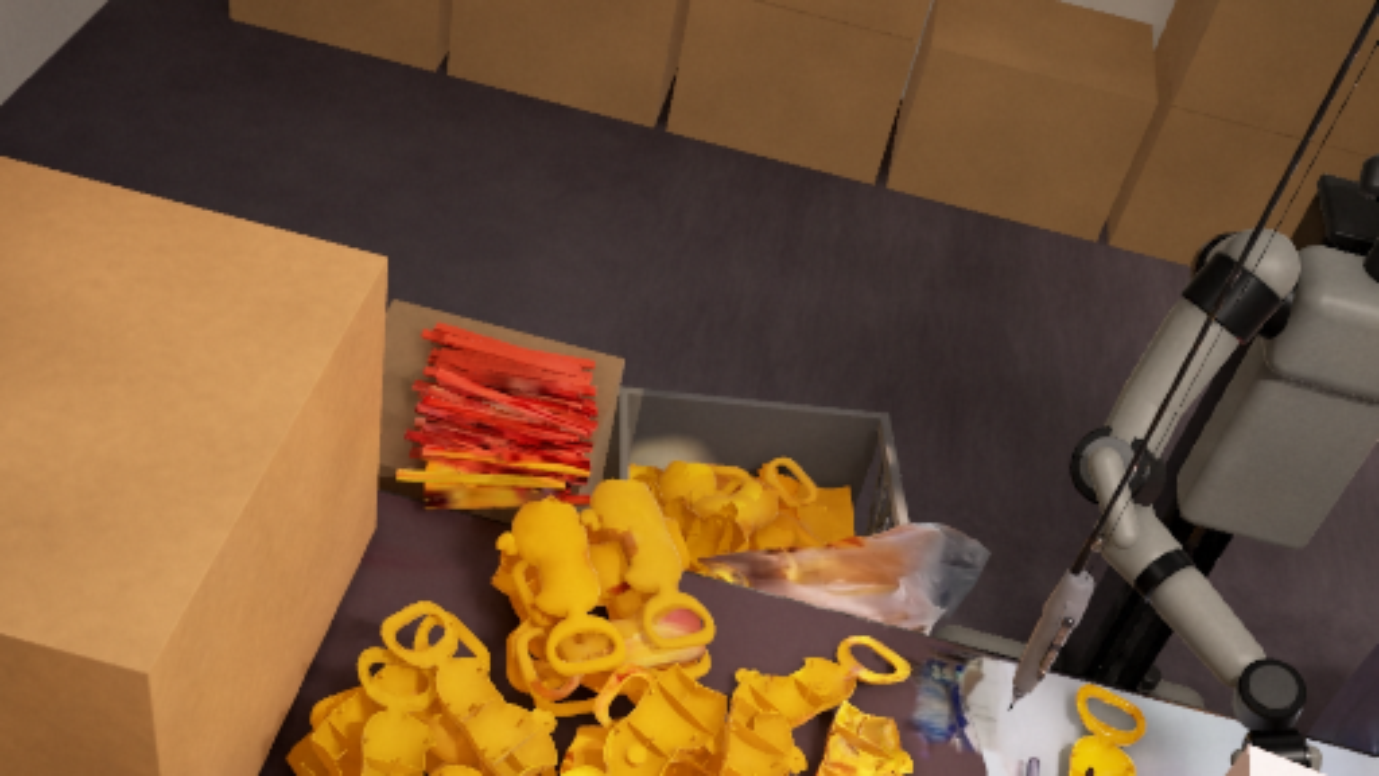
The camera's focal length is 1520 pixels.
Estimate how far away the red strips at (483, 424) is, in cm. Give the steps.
Physical size: about 21.4 cm
Endpoints: (418, 413), (592, 443)
Apparent size = sqrt((592 - 418)^2 + (443 - 413)^2) = 177 px
Depth = focal length * physical size / apparent size = 1520 * 21.4 / 177 = 183.8 cm
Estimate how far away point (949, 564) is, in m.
2.038
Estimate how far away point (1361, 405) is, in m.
1.777
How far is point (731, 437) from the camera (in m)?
2.276
